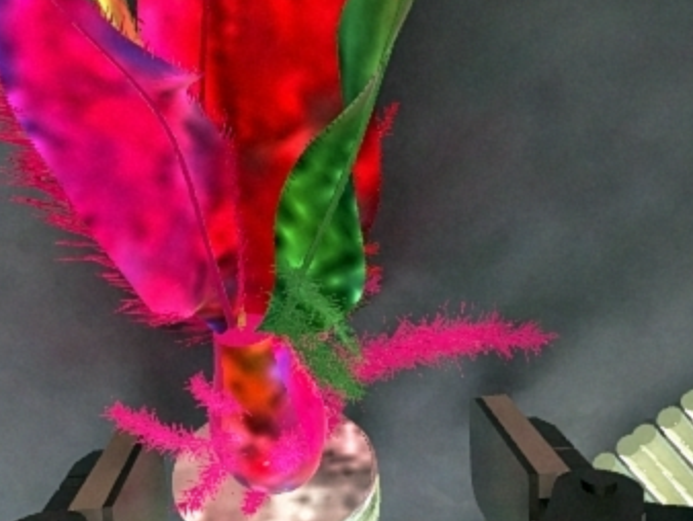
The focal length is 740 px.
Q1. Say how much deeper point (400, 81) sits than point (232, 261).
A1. Depth difference is 0.8 in.

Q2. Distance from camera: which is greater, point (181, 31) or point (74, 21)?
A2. Point (181, 31) is deeper.

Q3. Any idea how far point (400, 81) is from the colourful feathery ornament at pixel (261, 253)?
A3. I get 1.6 in.

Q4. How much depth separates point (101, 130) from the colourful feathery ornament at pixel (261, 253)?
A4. I'd say 1.4 in.

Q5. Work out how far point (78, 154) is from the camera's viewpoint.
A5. Around 3.6 in.

